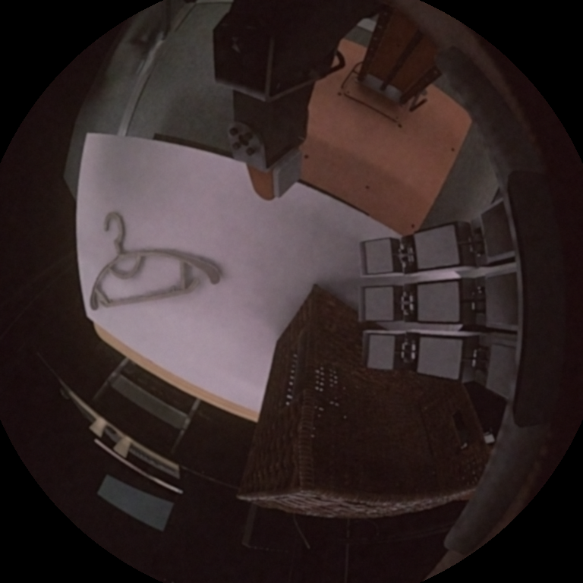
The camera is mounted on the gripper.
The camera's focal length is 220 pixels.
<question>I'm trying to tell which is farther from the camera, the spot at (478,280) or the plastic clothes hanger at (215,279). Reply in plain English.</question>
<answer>Farther: the plastic clothes hanger at (215,279)</answer>
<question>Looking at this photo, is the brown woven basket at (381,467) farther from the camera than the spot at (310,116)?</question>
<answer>no</answer>
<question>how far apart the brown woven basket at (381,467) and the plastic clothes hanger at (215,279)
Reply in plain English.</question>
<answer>Somewhere around 15.0 inches.</answer>
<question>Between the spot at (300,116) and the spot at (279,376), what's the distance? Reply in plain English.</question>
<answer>About 9.9 inches.</answer>
